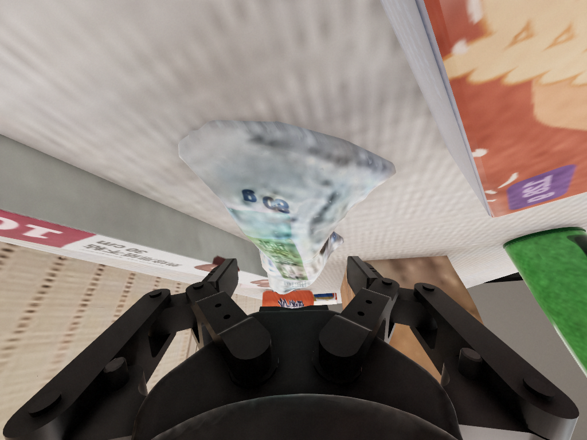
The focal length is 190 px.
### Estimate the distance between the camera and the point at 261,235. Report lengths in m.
Approximately 0.13 m.

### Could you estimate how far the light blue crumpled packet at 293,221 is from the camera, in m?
Approximately 0.12 m.

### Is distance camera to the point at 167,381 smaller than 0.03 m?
No.

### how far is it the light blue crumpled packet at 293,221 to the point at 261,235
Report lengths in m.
Approximately 0.03 m.

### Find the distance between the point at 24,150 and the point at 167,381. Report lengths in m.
Approximately 0.14 m.

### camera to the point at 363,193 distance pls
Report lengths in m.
Approximately 0.13 m.

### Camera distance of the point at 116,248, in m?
Approximately 0.13 m.

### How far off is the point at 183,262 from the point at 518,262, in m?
Approximately 0.38 m.

